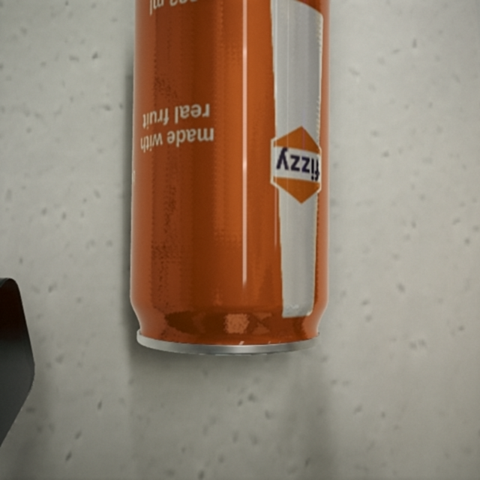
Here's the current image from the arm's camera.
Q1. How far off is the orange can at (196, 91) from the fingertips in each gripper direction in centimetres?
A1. 1.5 centimetres to the left, 3.2 centimetres up and 4.3 centimetres forward.

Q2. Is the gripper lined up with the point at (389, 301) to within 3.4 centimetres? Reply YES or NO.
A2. NO.

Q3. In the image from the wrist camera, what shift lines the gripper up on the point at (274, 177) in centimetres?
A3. 0.4 centimetres to the right and 1.2 centimetres up.

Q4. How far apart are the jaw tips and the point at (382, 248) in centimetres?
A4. 9.4 centimetres.

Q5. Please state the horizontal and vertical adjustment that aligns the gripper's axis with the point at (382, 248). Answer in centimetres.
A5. 4.6 centimetres to the right and 2.7 centimetres down.

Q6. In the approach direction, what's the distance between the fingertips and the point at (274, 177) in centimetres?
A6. 3.5 centimetres.

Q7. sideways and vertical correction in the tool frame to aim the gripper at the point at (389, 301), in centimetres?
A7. 4.8 centimetres to the right and 4.4 centimetres down.

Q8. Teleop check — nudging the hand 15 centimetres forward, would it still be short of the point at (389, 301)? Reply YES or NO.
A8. NO.

